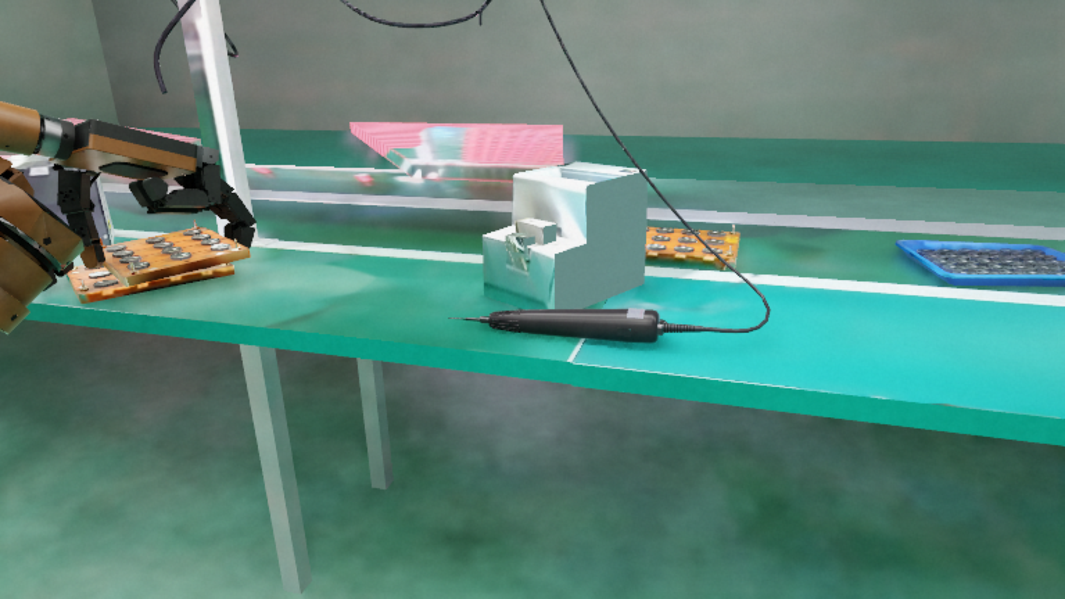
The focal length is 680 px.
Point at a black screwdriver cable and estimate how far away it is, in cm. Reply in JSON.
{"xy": [687, 327], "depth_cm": 69.2}
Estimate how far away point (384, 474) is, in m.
1.68
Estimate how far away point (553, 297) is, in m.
0.78
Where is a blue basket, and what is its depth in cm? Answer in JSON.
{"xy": [972, 279], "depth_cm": 86.2}
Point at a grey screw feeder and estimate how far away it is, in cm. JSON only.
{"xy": [556, 255], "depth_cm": 76.2}
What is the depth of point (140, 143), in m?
0.77
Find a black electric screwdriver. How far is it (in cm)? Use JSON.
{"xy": [583, 319], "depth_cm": 71.6}
